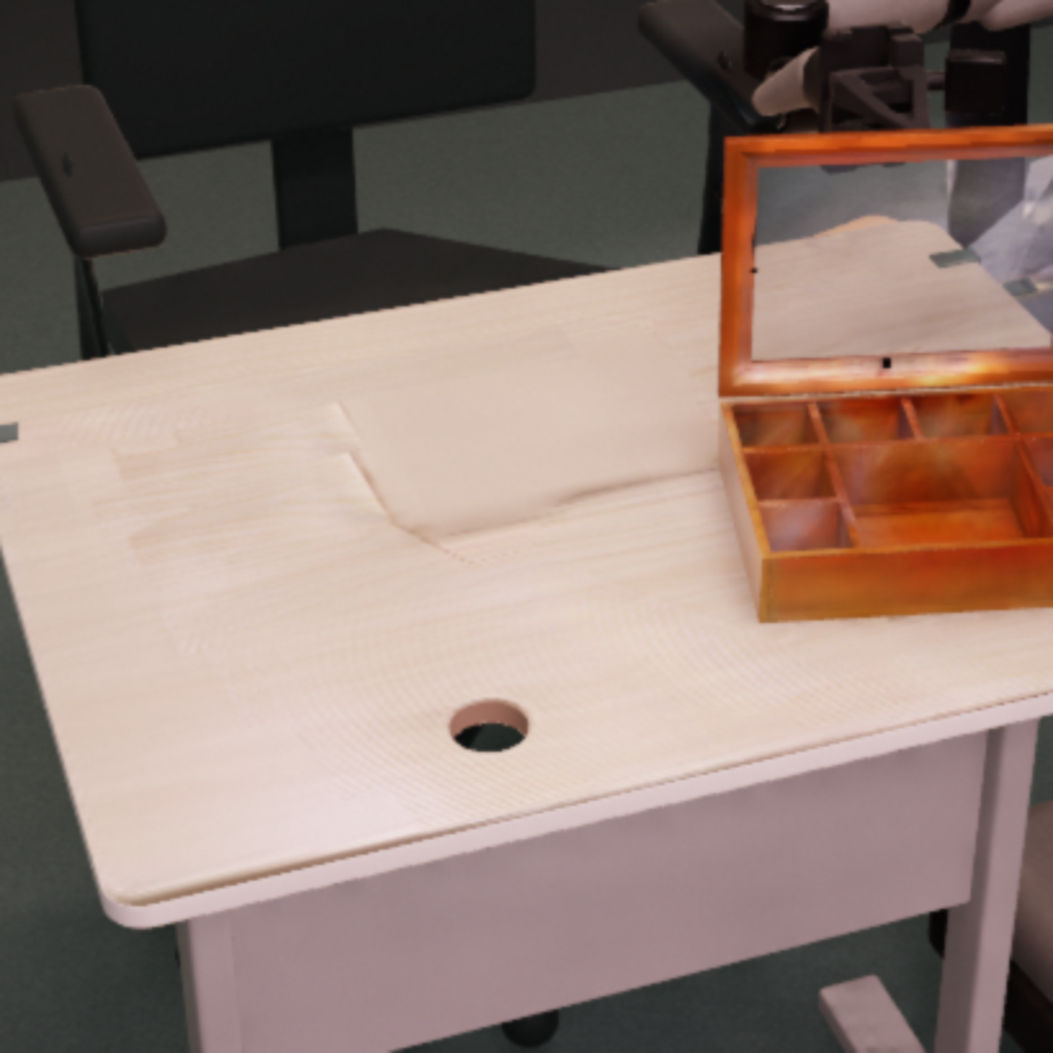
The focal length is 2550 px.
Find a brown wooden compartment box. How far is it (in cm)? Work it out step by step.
Location: (982, 235)
Endpoints: (919, 128), (945, 612)
Size in the image = √((945 - 919)² + (612 - 128)²) = 485 px
Physical size ≈ 32.1 cm
Distance = focal length × physical size / size in the image = 2550 × 32.1 / 485 = 168.8 cm
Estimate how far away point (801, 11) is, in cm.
189.2
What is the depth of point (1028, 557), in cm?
162.6
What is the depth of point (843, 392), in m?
1.776
